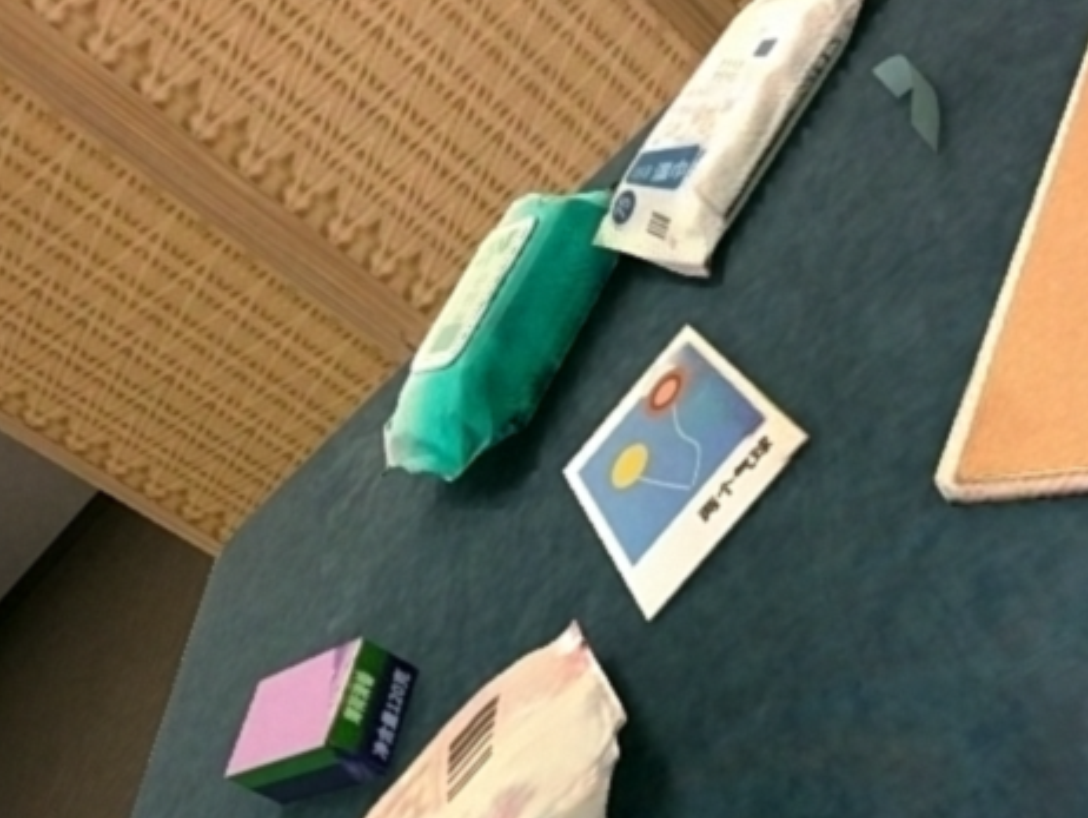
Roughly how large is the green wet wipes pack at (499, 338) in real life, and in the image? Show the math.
True span ≈ 17.5 cm
Opposite edges: (426, 471), (580, 193)
Span in the image = √((580 − 426)² + (471 − 193)²) = 318 px
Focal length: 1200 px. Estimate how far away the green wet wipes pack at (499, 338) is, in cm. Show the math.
Depth = focal length × true span ÷ span in the image = 1200 × 17.5 ÷ 318 = 66.0 cm
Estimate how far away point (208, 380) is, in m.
1.361
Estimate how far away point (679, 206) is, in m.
0.609
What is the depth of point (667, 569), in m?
0.479
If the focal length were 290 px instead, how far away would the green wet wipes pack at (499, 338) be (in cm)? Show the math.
Depth = focal length × true span ÷ span in the image = 290 × 17.5 ÷ 318 = 16.0 cm
